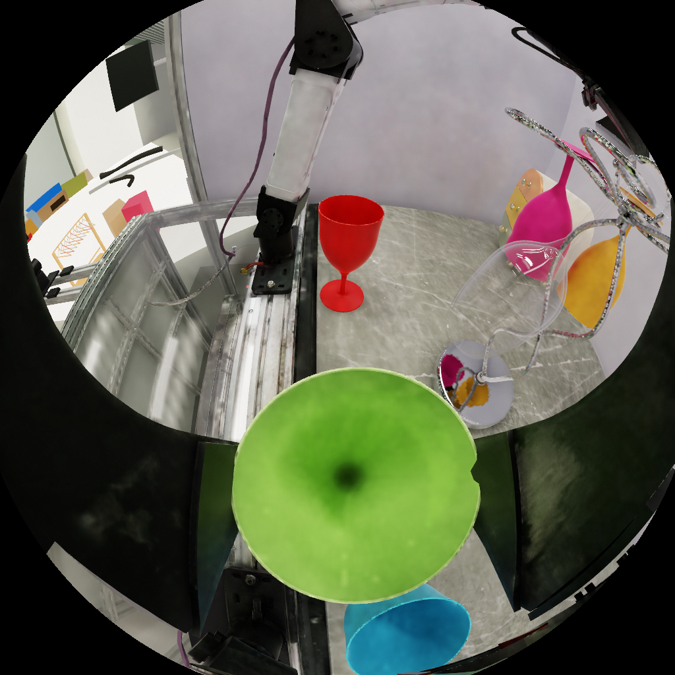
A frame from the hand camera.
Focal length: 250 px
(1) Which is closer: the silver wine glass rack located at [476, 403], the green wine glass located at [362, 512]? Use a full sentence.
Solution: Of the silver wine glass rack located at [476, 403] and the green wine glass located at [362, 512], the shallower in depth is the green wine glass.
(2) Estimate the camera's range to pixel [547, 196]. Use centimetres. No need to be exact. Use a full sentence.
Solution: The estimated depth of pixel [547, 196] from the camera is 18cm.
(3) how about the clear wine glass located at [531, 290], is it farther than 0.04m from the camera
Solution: yes
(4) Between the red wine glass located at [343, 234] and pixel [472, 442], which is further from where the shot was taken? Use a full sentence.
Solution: As for pixel [472, 442] and the red wine glass located at [343, 234], the farther away is the red wine glass located at [343, 234].
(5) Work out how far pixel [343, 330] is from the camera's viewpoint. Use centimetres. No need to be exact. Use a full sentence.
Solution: Relative to the camera, pixel [343, 330] sits at a depth of 39cm.
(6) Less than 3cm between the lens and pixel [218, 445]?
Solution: no
